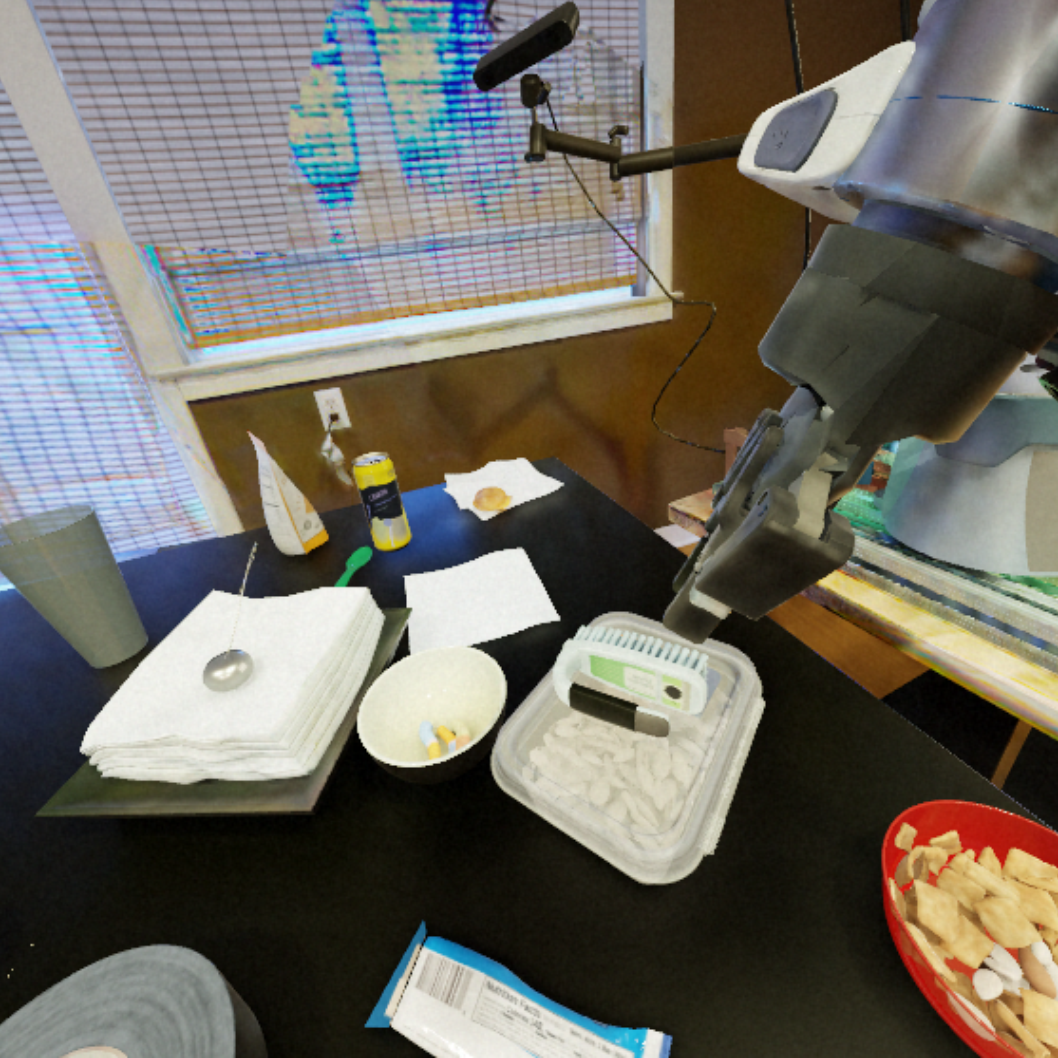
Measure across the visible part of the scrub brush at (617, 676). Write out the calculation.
Actual span ≈ 10.3 cm
Edges: (557, 657), (704, 703)
Apparent span = √((704 − 557)² + (703 − 657)²) = 154 px
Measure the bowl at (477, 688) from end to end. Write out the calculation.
Actual span ≈ 11.3 cm
Edges: (382, 767), (491, 657)
Apparent span = √((491 − 382)² + (767 − 657)²) = 155 px
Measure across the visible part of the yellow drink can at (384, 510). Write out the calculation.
Actual span ≈ 14.9 cm
Edges: (368, 453), (396, 550)
Apparent span = √((396 − 368)² + (550 − 453)²) = 101 px
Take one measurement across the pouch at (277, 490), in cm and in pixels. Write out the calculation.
Actual span ≈ 20.2 cm
Edges: (247, 430), (307, 551)
Apparent span = √((307 − 247)² + (551 − 430)²) = 135 px
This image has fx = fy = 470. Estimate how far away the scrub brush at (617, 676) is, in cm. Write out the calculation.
Distance = focal length × actual span ÷ apparent span = 470 × 10.3 ÷ 154 = 31.4 cm
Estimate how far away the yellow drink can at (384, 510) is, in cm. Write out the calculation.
Distance = focal length × actual span ÷ apparent span = 470 × 14.9 ÷ 101 = 69.3 cm
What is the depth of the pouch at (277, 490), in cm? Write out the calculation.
Distance = focal length × actual span ÷ apparent span = 470 × 20.2 ÷ 135 = 70.3 cm
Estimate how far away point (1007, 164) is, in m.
0.11
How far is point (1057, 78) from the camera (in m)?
0.11
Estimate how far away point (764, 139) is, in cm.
18.2
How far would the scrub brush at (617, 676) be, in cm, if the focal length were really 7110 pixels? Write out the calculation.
Distance = focal length × actual span ÷ apparent span = 7110 × 10.3 ÷ 154 = 475.5 cm
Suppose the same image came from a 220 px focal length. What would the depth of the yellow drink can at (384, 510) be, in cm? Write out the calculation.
Distance = focal length × actual span ÷ apparent span = 220 × 14.9 ÷ 101 = 32.5 cm
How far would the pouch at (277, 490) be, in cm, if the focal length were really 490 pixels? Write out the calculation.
Distance = focal length × actual span ÷ apparent span = 490 × 20.2 ÷ 135 = 73.3 cm
